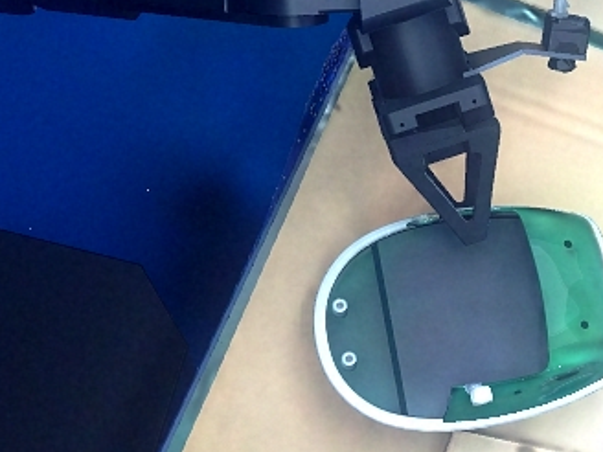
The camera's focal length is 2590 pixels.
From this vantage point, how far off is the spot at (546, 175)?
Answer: 1.73 meters
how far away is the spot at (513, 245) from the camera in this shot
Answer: 1.61 meters
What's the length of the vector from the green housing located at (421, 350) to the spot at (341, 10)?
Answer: 0.22 meters
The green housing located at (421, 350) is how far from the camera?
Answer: 1.59 meters
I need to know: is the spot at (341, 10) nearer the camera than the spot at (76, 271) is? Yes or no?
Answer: yes
